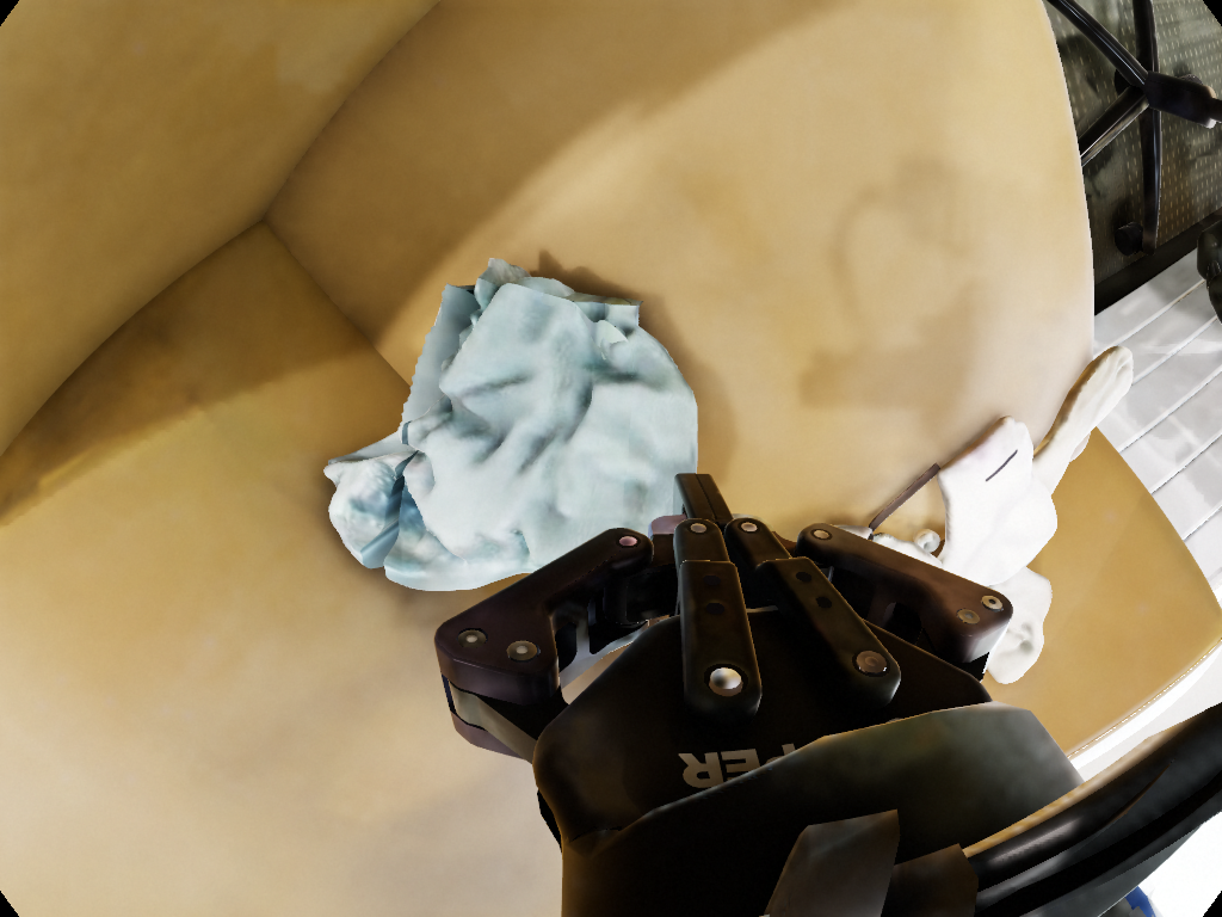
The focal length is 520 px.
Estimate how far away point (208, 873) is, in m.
0.12
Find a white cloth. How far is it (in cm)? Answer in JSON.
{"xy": [997, 535], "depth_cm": 29.8}
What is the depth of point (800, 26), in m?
0.15
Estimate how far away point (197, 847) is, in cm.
12.4
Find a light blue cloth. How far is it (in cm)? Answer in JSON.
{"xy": [573, 454], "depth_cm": 21.7}
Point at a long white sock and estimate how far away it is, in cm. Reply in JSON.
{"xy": [1109, 376], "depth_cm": 26.5}
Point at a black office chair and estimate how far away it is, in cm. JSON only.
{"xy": [1137, 242], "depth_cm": 52.0}
